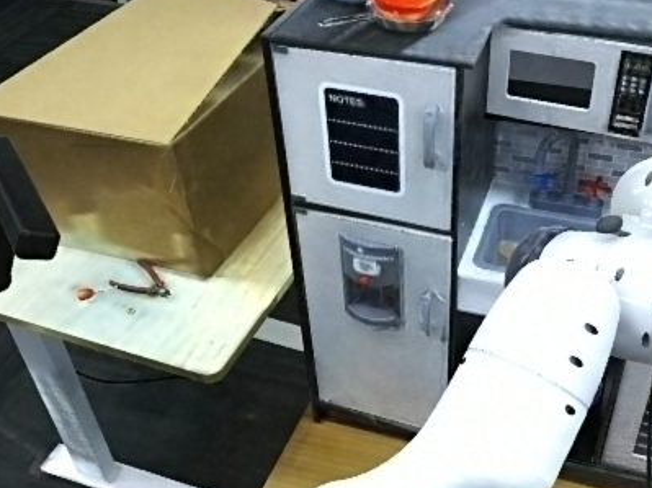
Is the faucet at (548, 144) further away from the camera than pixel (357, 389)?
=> no
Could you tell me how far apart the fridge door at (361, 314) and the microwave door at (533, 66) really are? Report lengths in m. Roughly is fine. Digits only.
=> 0.5
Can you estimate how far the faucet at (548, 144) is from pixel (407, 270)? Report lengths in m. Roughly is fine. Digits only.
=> 0.3
